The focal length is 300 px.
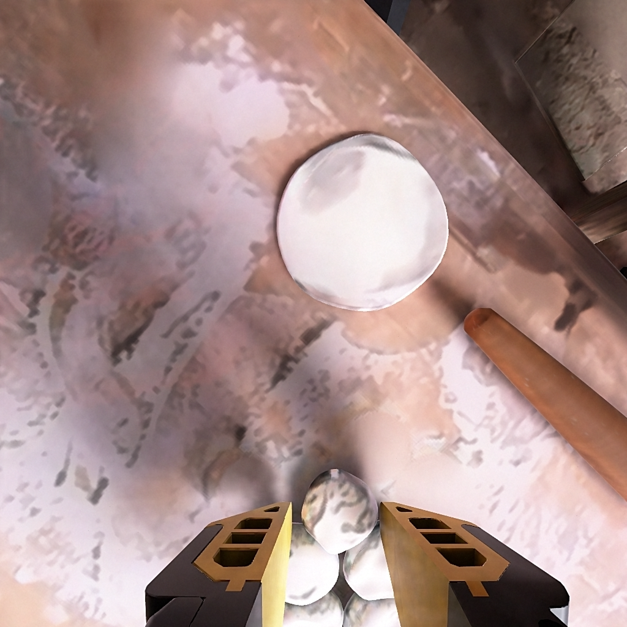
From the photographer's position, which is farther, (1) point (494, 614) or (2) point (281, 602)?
(2) point (281, 602)

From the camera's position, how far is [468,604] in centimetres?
6.3

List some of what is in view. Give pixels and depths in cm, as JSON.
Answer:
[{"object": "white dough disc", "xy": [330, 214], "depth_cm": 12.2}, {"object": "white dough ball", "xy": [340, 515], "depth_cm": 12.3}, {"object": "brown wooden rolling pin", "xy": [602, 435], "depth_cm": 10.8}]

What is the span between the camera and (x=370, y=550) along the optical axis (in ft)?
0.40

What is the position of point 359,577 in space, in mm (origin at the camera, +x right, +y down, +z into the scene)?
(19, 110, 123)

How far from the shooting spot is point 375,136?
0.393 feet

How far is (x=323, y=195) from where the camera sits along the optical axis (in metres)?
0.12

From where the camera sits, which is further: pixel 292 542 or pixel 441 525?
pixel 292 542

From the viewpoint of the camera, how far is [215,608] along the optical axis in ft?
0.19

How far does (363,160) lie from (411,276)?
2.01 inches

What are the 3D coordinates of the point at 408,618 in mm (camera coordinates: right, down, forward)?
(30, 96, 93)

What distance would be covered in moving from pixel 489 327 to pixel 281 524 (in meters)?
0.10

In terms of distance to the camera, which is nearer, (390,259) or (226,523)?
(226,523)

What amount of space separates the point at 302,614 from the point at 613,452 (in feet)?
0.45

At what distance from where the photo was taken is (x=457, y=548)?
8.3 centimetres

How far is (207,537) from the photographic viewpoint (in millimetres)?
90

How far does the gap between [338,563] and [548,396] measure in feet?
0.36

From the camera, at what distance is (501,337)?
0.357 ft
